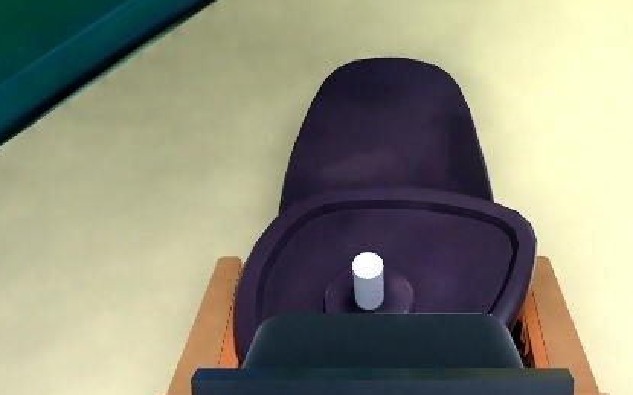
Could you figure out which of the point at <583, 331> and the point at <247, 17> is farther away?
a. the point at <583, 331> b. the point at <247, 17>
Answer:
b
From the camera, how far is the point at <584, 362>?
a. 4.7 inches b. 2.3 inches c. 19.5 inches d. 9.6 inches
Answer:
a
Need to know the nearer one: the point at <58, 359> or the point at <203, 321>.
a. the point at <58, 359> b. the point at <203, 321>
Answer:
b
What's the spatial distance between the point at <539, 362> and the point at <203, 321>?
a. 1.2 inches b. 2.2 inches c. 0.7 inches d. 4.1 inches
Answer:
b
Checking: how far is the point at <525, 177> from my camera right now?
a. 11.7 inches b. 7.4 inches
Answer:
b
Estimate the camera's range to the point at <539, 362>.
a. 6.6 inches b. 3.4 inches c. 4.7 inches
Answer:
c
